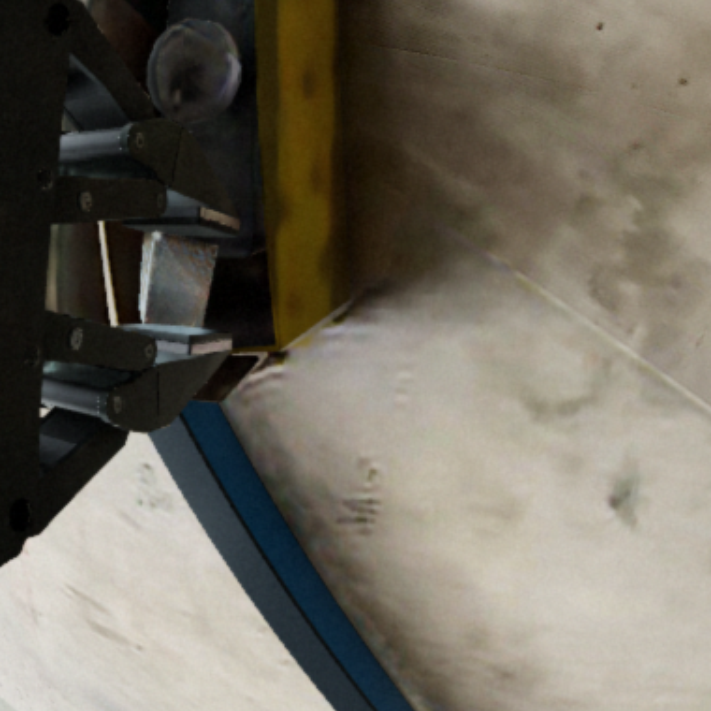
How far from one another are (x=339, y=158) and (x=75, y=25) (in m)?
0.124

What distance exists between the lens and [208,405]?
268mm

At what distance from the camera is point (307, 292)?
0.195 metres

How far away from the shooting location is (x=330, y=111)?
0.196 metres

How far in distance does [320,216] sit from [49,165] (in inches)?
5.03

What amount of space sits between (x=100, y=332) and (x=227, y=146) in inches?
3.94

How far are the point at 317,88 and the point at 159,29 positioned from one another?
0.072 meters

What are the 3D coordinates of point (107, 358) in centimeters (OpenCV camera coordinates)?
(-4.9, 0.1, 11.2)

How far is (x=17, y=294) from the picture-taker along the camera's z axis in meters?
0.075

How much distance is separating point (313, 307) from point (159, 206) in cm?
8.2

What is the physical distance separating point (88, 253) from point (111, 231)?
0.045ft

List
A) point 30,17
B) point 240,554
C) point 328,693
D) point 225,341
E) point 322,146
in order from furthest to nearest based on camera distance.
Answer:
point 328,693, point 240,554, point 322,146, point 225,341, point 30,17

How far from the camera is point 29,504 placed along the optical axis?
8.0 centimetres

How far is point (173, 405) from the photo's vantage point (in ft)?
0.452

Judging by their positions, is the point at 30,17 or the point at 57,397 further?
the point at 57,397

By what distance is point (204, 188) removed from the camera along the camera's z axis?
0.143 m

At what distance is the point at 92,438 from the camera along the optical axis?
11.8 centimetres

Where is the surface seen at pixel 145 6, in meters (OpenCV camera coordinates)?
(-0.081, -0.124, 0.187)

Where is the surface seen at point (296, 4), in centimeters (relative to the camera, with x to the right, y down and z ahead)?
(-2.1, -10.7, 16.4)

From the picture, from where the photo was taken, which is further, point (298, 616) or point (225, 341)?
point (298, 616)

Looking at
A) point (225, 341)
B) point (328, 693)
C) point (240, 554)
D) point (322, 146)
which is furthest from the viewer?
point (328, 693)

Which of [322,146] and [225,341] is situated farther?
[322,146]

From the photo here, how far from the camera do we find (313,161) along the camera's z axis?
0.189 meters
